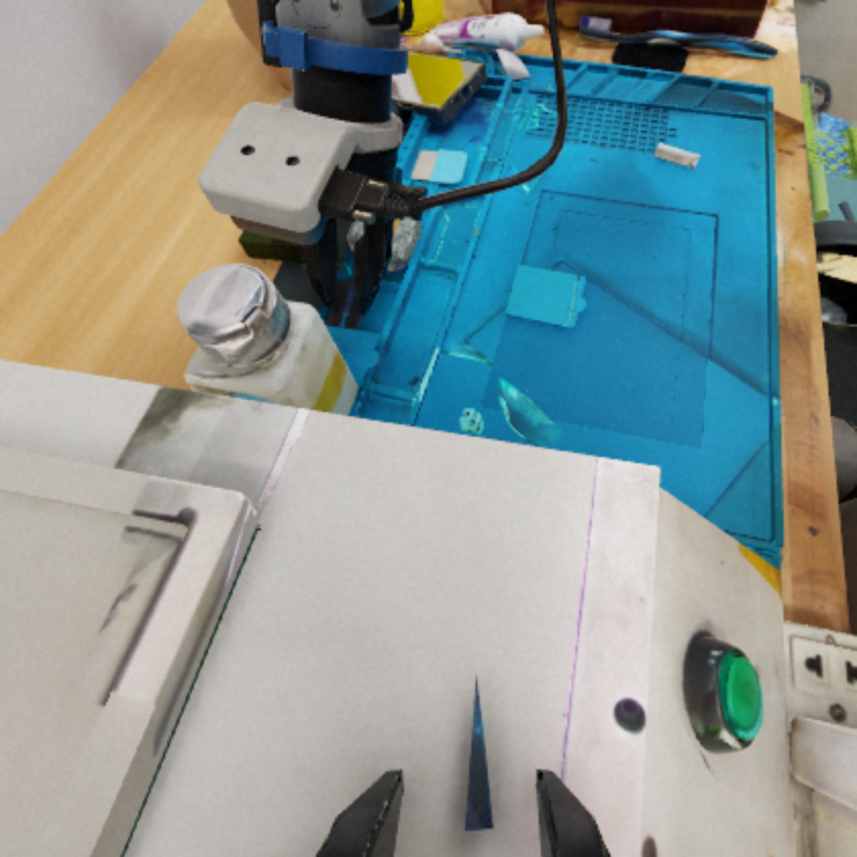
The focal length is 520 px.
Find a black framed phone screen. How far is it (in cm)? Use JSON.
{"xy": [423, 84], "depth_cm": 45.4}
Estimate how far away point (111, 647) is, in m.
0.13
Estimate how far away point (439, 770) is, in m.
0.14
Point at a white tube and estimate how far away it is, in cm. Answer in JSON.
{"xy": [500, 25], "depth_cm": 47.1}
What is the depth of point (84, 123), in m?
0.45
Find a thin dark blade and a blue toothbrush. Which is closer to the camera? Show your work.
Thin dark blade: pixel (480, 794), depth: about 12.8 cm
Blue toothbrush: pixel (586, 25), depth: about 50.4 cm
Compare the depths: 12.8 < 50.4
Closer to the camera: thin dark blade
